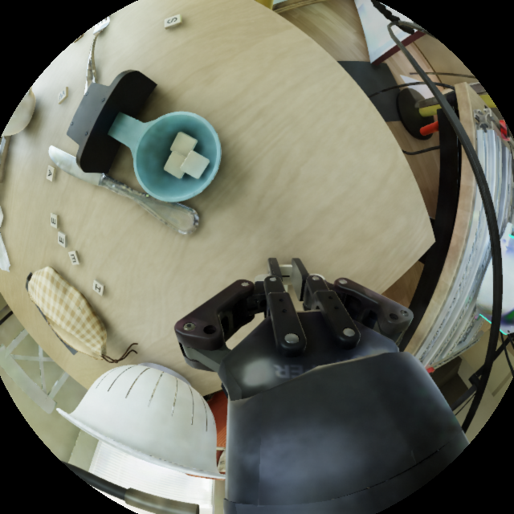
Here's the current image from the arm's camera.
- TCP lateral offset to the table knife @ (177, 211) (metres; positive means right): -0.10
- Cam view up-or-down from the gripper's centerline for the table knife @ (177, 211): up
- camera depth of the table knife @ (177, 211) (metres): 0.16
